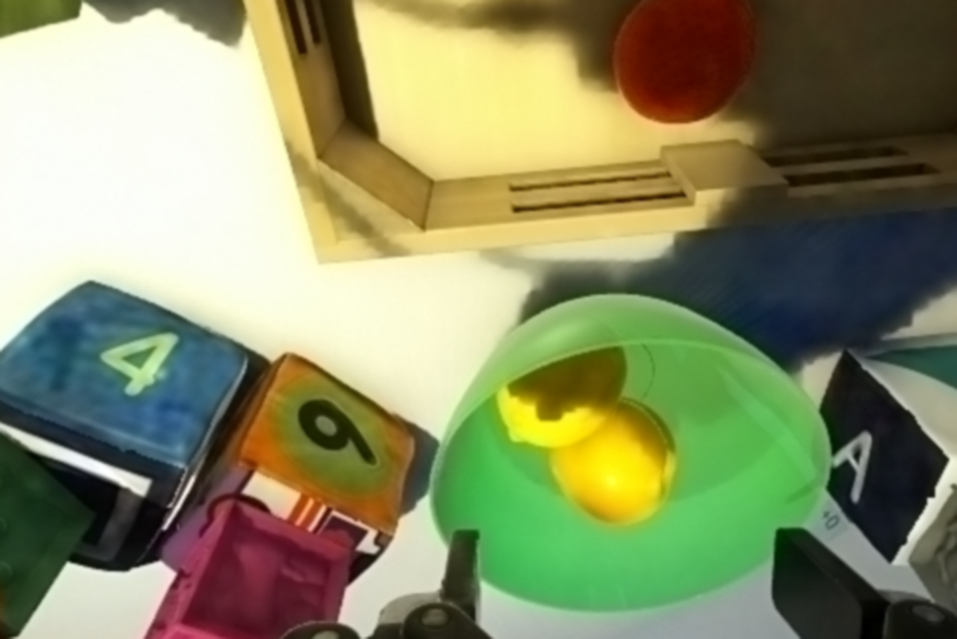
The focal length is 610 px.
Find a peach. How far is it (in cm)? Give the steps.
Position in the image: (635, 462)
Opposite edges: (573, 502), (670, 431)
Span in the image = sqrt((670 - 573)**2 + (502 - 431)**2) = 120 px
True span ~ 5.5 cm
Distance = focal length * true span / span in the image = 610 * 5.5 / 120 = 28.0 cm
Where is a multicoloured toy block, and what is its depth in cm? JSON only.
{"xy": [301, 478], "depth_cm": 24.4}
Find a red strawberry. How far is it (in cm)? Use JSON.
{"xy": [705, 42], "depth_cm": 17.9}
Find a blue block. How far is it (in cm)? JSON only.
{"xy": [128, 379], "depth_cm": 24.2}
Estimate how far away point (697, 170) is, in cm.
21.3
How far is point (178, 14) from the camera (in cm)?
21.1
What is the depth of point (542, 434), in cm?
25.5
